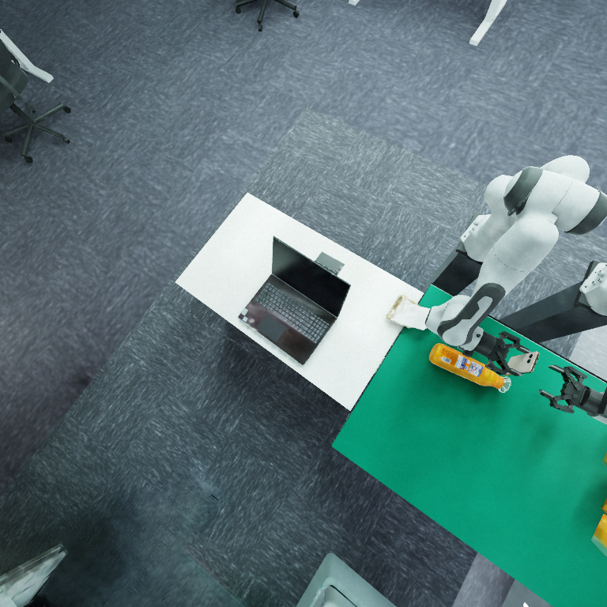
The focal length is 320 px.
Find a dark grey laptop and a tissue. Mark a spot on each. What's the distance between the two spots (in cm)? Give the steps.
Dark grey laptop: pixel (294, 305), depth ≈ 140.7 cm
Tissue: pixel (411, 319), depth ≈ 131.0 cm
Gap across the image ≈ 49.1 cm
Depth gap = 140.7 - 131.0 = 9.7 cm
Straight-line distance = √(gap across the image² + depth gap²) = √(49.1² + 9.7²) = 50.0 cm
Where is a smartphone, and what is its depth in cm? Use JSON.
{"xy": [519, 364], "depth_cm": 105.9}
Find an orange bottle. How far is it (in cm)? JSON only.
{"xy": [454, 358], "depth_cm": 122.4}
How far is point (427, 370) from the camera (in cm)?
129.3
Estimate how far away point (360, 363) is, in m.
1.329
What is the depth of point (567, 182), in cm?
72.0
